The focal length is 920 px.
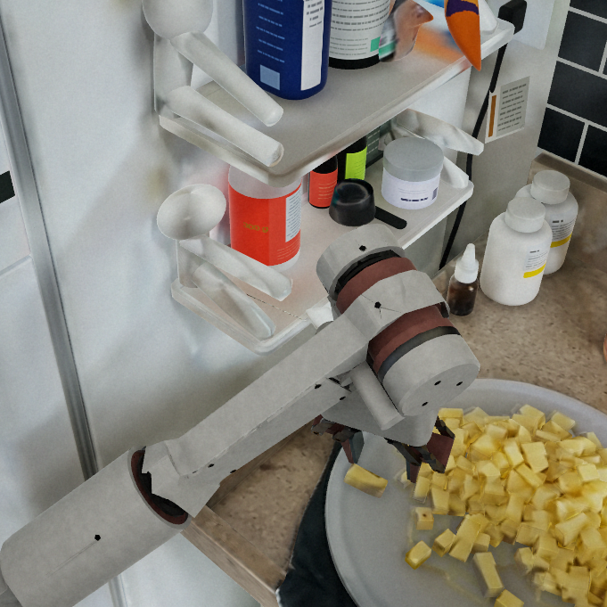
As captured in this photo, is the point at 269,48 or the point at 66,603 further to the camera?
the point at 269,48

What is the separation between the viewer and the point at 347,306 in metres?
0.47

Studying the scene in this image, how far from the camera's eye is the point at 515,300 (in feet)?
3.30

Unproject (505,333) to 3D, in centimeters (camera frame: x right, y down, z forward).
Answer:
(21.7, 3.2, 98.7)

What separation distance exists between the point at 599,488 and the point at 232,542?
31.5 centimetres

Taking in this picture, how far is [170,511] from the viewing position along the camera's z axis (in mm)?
490

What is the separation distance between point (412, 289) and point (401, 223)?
1.292 ft

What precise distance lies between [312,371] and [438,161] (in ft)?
1.39

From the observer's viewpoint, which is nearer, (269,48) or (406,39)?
(269,48)

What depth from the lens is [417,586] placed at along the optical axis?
29.66 inches

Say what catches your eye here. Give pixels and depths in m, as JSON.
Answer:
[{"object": "potato cube", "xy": [365, 479], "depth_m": 0.815}, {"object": "dark grey towel", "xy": [314, 605], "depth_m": 0.725}, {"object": "white plastic bottle", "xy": [506, 285], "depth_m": 0.994}]

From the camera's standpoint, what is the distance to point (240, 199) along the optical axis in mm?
738

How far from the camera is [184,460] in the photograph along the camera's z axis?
484mm

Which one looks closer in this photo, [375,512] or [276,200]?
[276,200]

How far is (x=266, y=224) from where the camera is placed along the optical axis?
2.450ft

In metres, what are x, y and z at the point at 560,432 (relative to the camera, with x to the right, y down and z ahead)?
(0.238, 0.120, 0.855)

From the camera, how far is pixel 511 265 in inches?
38.37

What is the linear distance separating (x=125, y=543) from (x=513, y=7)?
2.256ft
